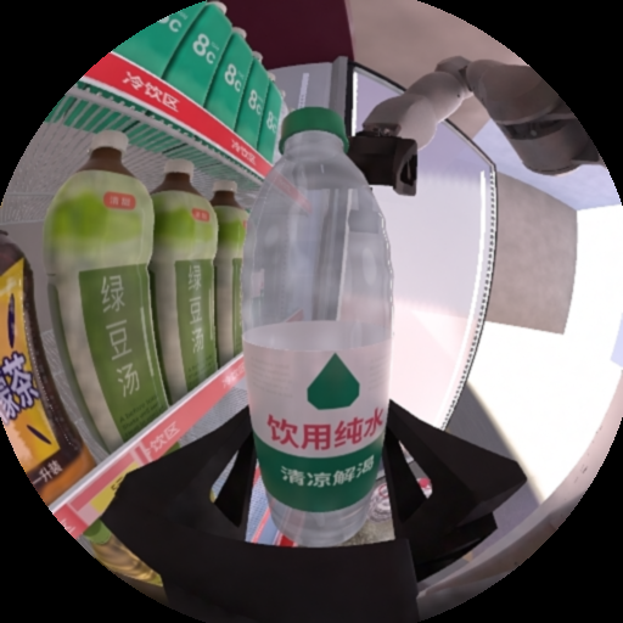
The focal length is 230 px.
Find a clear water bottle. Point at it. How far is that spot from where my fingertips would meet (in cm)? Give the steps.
Where the fingertips would meet: pixel (318, 409), depth ≈ 10.7 cm
Clear water bottle: pixel (308, 269), depth ≈ 6.2 cm
Ahead = object depth - fingertip depth = 6.2 - 10.7 = -4.5 cm
Right of the fingertips ≈ -0.4 cm
Down from the fingertips ≈ -6.1 cm
Distance = √(ahead² + right² + down²) = √((-4.5)² + (-0.4)² + (-6.1)²) = 7.6 cm
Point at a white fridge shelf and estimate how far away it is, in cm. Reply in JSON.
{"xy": [197, 146], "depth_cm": 13.7}
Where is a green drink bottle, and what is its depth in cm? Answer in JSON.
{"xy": [112, 334], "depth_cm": 10.3}
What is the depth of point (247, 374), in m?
0.079
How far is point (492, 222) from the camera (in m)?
0.765
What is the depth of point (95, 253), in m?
0.082
